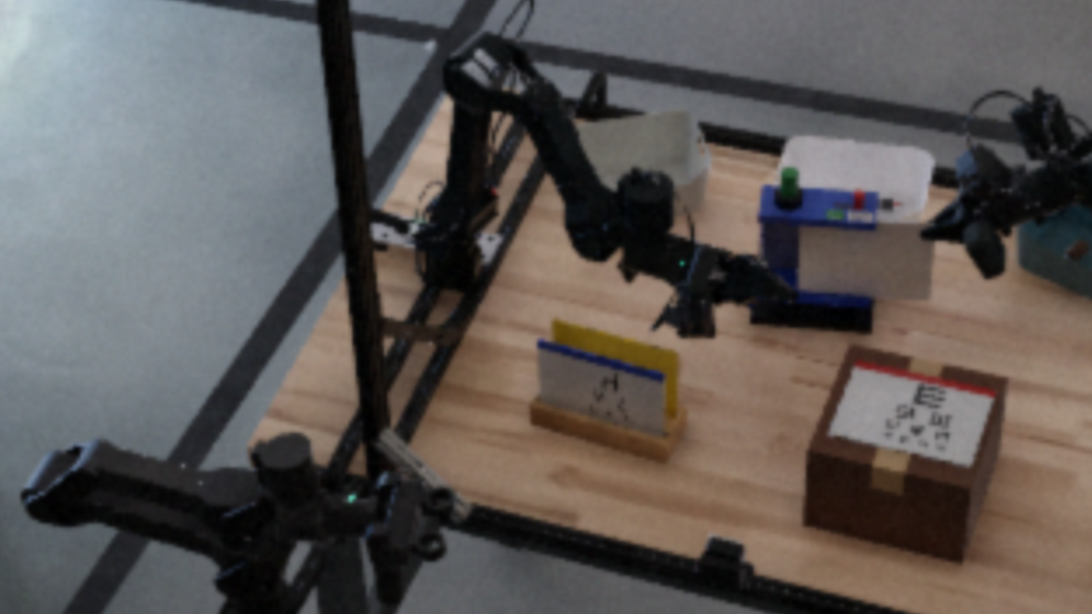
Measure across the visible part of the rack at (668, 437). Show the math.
Actual size ≈ 18.5 cm
Edges: (530, 419), (679, 437)
Size in the image = √((679 − 530)² + (437 − 419)²) = 150 px
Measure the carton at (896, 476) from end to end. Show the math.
Actual size ≈ 22.2 cm
Edges: (880, 544), (926, 359)
Size in the image = √((926 − 880)² + (544 − 359)²) = 191 px
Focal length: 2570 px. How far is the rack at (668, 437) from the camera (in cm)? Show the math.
Depth = focal length × actual size ÷ size in the image = 2570 × 18.5 ÷ 150 = 317.0 cm
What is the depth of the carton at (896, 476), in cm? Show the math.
Depth = focal length × actual size ÷ size in the image = 2570 × 22.2 ÷ 191 = 298.7 cm
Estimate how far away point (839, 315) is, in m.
3.22
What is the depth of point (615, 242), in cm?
306.3
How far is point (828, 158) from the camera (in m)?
3.38
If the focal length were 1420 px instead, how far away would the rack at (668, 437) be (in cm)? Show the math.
Depth = focal length × actual size ÷ size in the image = 1420 × 18.5 ÷ 150 = 175.1 cm
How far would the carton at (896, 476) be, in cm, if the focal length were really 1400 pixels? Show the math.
Depth = focal length × actual size ÷ size in the image = 1400 × 22.2 ÷ 191 = 162.7 cm
